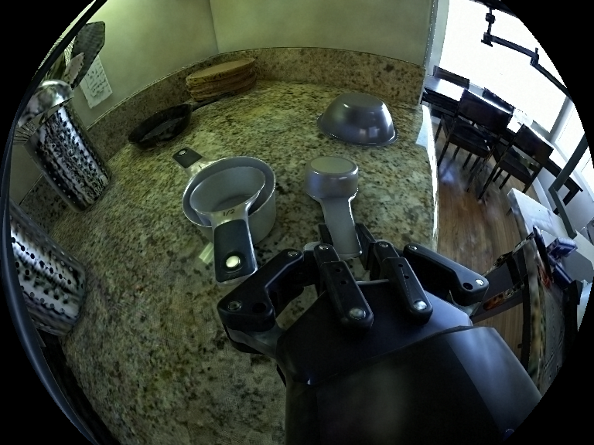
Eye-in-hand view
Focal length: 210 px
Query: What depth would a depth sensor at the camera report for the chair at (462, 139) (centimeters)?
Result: 118.6 cm
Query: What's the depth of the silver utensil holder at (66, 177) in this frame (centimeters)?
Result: 17.9 cm
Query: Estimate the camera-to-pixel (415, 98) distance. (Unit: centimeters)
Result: 38.1 cm
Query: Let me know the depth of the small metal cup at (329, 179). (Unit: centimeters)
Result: 18.4 cm
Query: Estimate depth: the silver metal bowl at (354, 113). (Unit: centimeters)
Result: 26.0 cm
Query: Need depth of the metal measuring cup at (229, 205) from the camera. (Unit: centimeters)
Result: 21.2 cm
